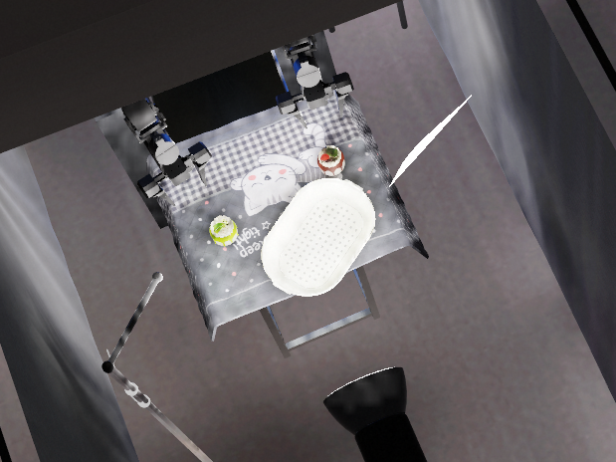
> Please tell me the depth of the white oval basket at <293, 250> as seen from the camera. Round it. Write numbers in words.
Four hundred thirty-six centimetres.
> How far is the surface at <350, 121> to the surface at <111, 360>? Round it. Write numbers in words.
One hundred four centimetres.
> What is the depth value of the surface at <327, 176>? Round it. Write numbers in words.
Four hundred forty-three centimetres.
> how far is the white oval basket at <293, 250> from the surface at <326, 88> in real life
Round it. Write numbers in words.
Forty-three centimetres.
